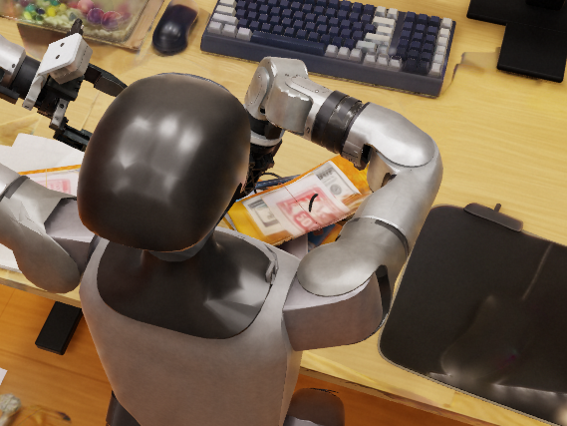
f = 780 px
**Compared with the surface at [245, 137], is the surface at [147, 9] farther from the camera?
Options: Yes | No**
Yes

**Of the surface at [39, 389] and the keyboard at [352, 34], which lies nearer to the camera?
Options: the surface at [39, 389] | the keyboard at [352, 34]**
the keyboard at [352, 34]

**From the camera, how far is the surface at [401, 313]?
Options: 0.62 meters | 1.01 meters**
1.01 meters

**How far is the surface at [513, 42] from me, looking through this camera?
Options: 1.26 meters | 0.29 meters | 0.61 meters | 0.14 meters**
1.26 meters

